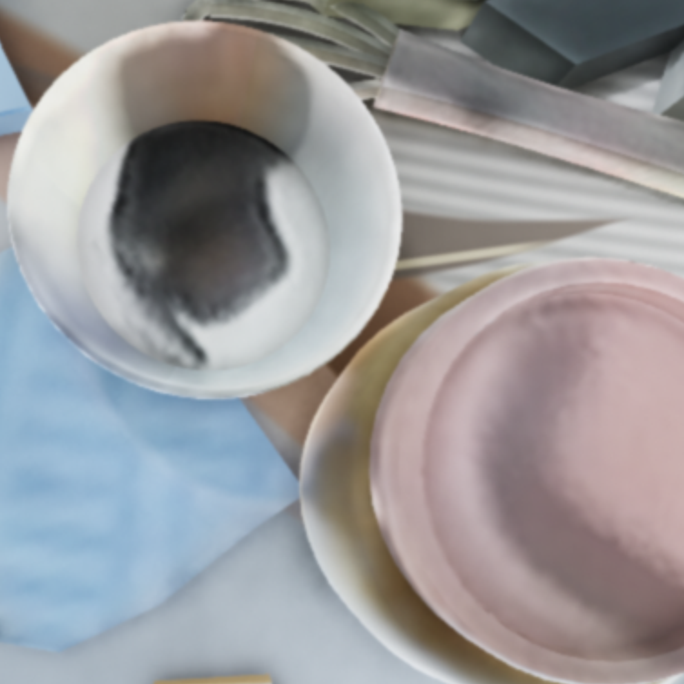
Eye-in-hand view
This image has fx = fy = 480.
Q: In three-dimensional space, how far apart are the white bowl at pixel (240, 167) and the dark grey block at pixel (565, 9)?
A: About 5.2 in.
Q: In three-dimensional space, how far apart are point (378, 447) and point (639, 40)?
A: About 7.5 in.
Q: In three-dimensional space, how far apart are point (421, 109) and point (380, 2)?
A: About 1.7 in.
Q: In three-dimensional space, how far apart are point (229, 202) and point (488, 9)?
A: About 4.8 in.
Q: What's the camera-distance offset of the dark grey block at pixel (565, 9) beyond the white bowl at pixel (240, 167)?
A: About 2.2 in.
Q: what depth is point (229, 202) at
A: About 6.3 in.
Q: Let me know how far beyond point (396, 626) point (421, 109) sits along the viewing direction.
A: About 3.6 in.
